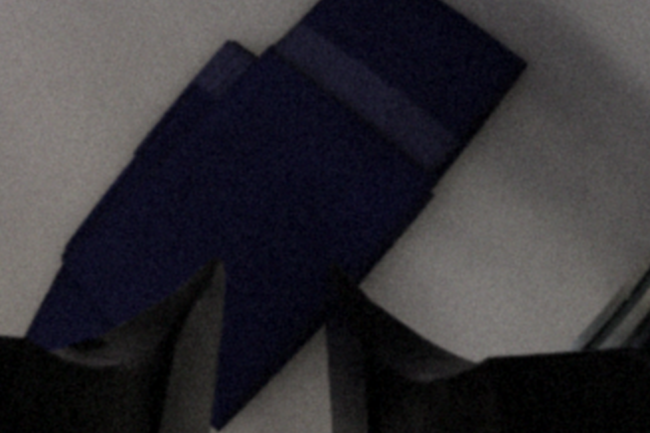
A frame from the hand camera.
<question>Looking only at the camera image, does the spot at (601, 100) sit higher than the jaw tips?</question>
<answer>yes</answer>
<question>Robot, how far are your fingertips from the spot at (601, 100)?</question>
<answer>8.2 inches</answer>
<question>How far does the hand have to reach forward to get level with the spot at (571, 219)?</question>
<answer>2.3 inches</answer>
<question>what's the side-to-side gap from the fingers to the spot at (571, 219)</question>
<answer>5.9 inches to the right</answer>
